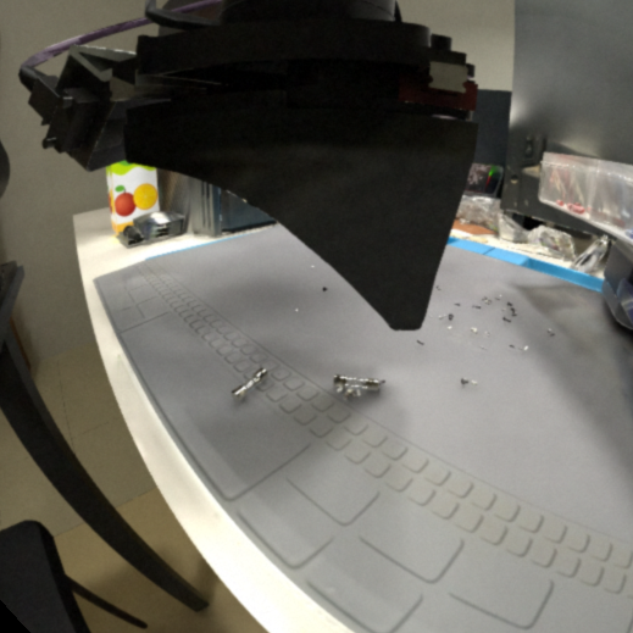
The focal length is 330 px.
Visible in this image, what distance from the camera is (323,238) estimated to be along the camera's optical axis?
0.330ft

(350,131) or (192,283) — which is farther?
(192,283)

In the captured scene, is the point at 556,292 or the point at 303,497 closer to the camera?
the point at 303,497

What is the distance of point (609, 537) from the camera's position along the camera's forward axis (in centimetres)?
6.0

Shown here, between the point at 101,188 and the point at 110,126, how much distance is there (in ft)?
5.667

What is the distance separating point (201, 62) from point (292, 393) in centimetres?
12.5

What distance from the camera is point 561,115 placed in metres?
0.278

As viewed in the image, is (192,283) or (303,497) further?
(192,283)

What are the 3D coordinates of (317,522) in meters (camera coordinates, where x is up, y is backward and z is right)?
(-0.064, -0.091, -0.002)

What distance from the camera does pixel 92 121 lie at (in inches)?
3.66

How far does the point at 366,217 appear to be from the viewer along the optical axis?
0.092 m

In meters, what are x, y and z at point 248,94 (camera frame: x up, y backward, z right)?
(0.054, -0.069, -0.019)

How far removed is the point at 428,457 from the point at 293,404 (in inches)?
2.31

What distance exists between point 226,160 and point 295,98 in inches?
0.96

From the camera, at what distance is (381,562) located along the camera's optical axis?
3.03 inches

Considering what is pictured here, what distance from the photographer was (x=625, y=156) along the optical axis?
23.1cm

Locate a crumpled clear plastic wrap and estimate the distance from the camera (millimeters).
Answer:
[549,242], 352 millimeters

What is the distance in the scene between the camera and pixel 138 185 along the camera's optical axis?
1.388 feet
